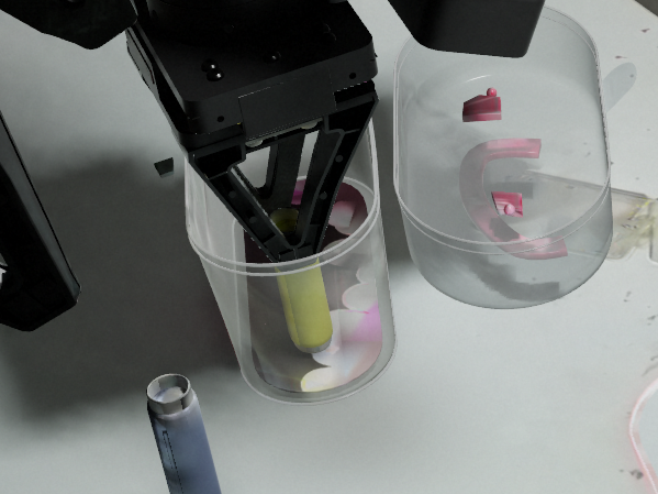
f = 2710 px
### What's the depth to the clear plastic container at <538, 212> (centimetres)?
99.1

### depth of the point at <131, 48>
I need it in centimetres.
92.7

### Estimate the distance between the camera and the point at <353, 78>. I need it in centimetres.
87.2

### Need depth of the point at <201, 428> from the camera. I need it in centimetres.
90.3

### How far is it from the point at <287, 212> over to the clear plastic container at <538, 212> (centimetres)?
9.6

